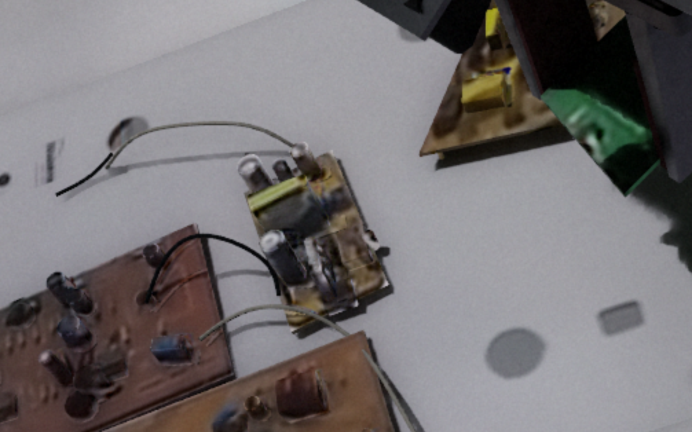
Of the two, the spot at (535, 44) and the small tan circuit board at (310, 277), the one nearest the camera is the spot at (535, 44).
In camera coordinates, the spot at (90, 251) has a depth of five hundred eighteen millimetres.
Of the two, the spot at (8, 150) and the spot at (449, 310), the one nearest the camera is the spot at (449, 310).
